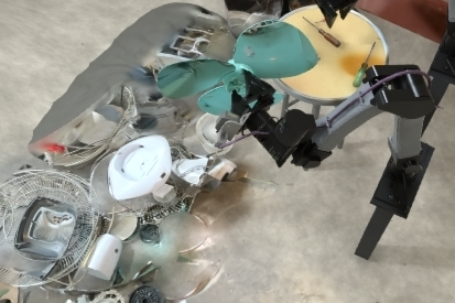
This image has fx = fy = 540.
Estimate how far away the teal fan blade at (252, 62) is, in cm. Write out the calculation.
True size ≈ 33.1 cm
Opposite edges: (176, 99), (307, 37)
Size in pixels = √((307 - 176)² + (99 - 37)²) = 145 px
Depth = focal length × true size / size in pixels = 540 × 33.1 / 145 = 123.3 cm
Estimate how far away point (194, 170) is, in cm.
200.1
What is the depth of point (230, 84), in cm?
123.6
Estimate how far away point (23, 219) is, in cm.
191.7
